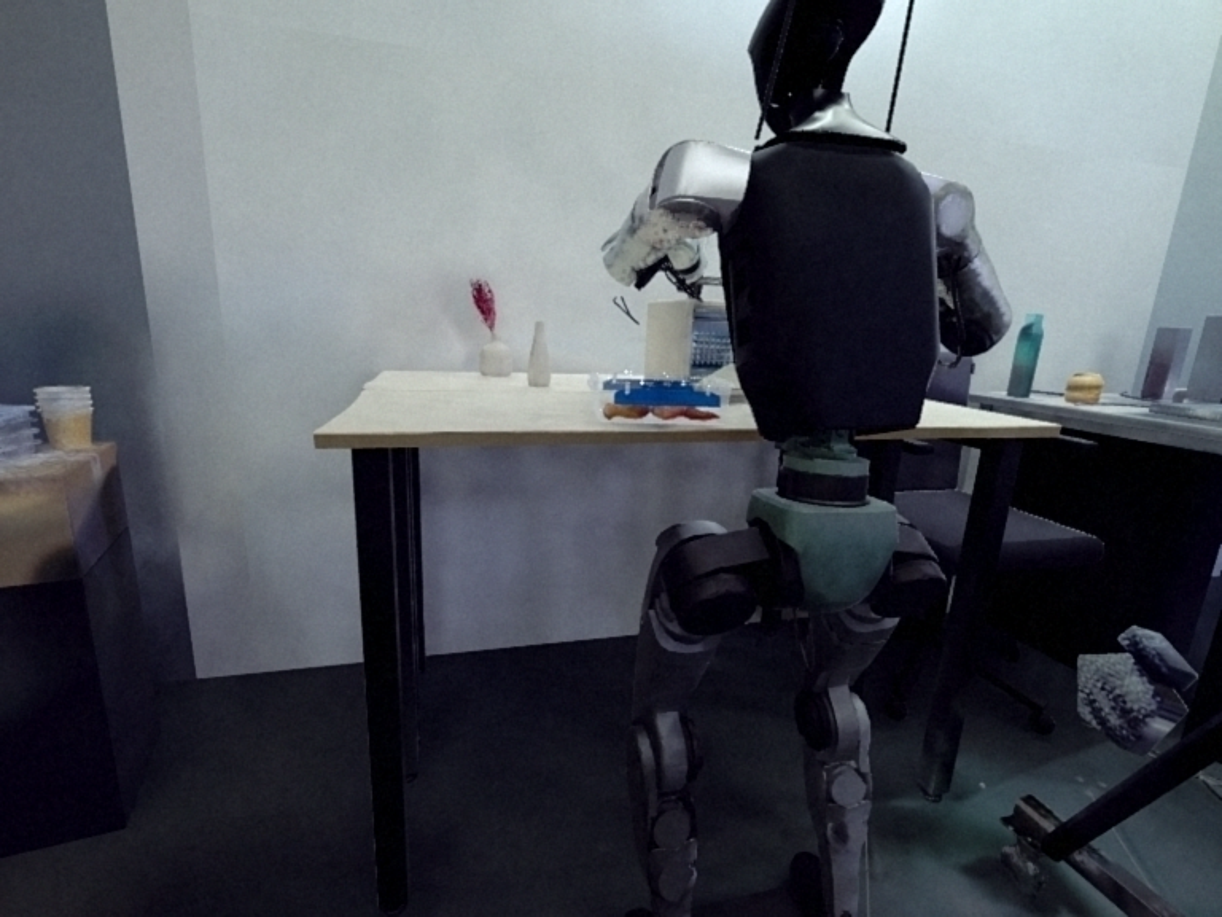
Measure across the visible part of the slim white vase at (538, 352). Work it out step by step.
True size: about 13.1 cm
Edges: (538, 321), (538, 386)
Apparent size = 386 - 321 = 65 px
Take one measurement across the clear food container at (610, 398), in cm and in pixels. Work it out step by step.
True size: about 19.2 cm
Edges: (593, 396), (728, 399)
Apparent size = sqrt((728 - 593)^2 + (399 - 396)^2) = 135 px
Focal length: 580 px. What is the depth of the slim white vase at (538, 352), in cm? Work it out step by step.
Depth = focal length * true size / apparent size = 580 * 13.1 / 65 = 116.9 cm
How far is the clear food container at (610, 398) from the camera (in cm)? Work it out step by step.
Depth = focal length * true size / apparent size = 580 * 19.2 / 135 = 82.5 cm
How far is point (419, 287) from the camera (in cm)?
139.2
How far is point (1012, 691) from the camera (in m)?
1.447
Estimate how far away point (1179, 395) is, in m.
1.789
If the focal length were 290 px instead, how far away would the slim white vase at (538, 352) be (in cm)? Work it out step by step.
Depth = focal length * true size / apparent size = 290 * 13.1 / 65 = 58.4 cm
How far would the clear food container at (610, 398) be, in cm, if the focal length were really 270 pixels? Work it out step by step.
Depth = focal length * true size / apparent size = 270 * 19.2 / 135 = 38.4 cm
